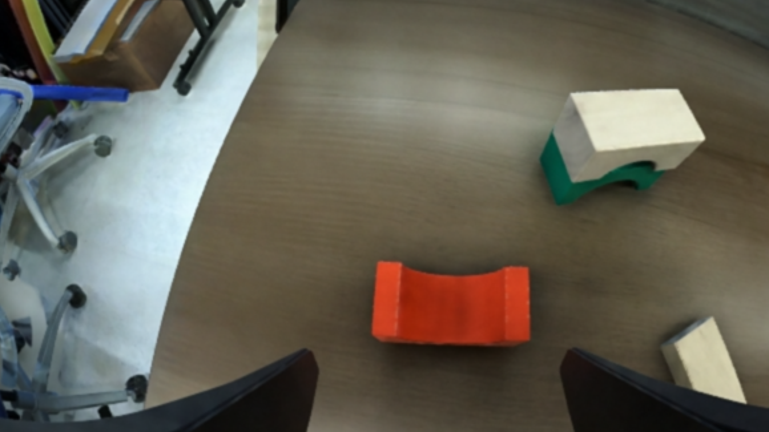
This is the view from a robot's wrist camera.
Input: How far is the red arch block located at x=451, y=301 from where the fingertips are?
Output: 5.7cm
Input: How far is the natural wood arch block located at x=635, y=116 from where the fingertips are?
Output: 12.4cm
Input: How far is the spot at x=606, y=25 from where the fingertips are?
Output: 27.5cm
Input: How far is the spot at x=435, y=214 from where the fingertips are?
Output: 9.5cm
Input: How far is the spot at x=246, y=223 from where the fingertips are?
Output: 13.4cm
